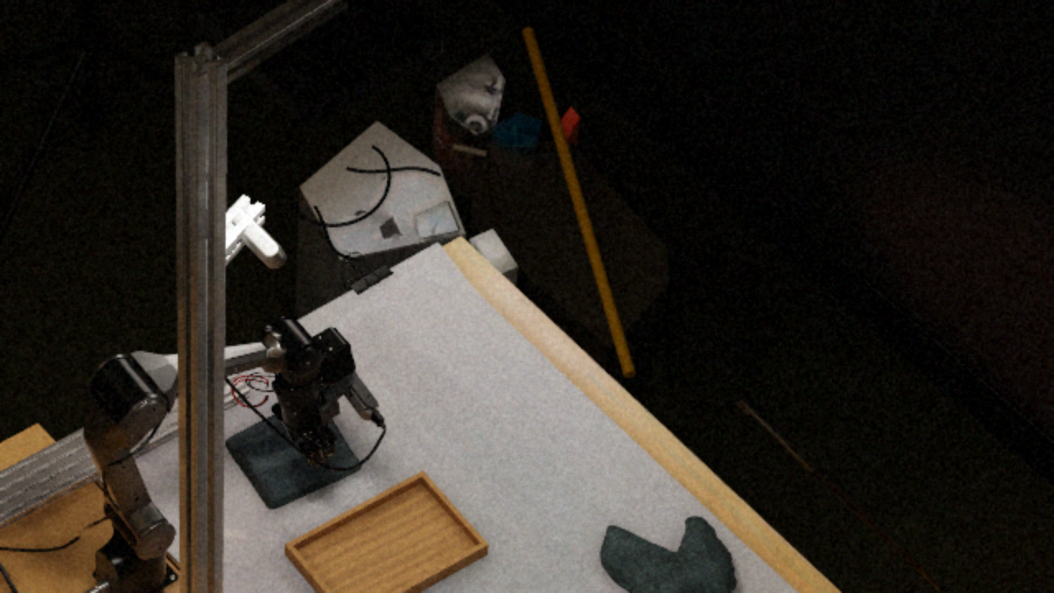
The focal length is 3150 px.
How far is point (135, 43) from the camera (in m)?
6.182
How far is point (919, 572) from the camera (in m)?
5.473
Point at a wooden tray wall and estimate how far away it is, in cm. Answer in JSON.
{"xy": [455, 567], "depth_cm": 446.5}
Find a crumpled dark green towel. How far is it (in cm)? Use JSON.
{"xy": [708, 560], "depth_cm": 445.3}
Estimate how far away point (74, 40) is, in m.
5.762
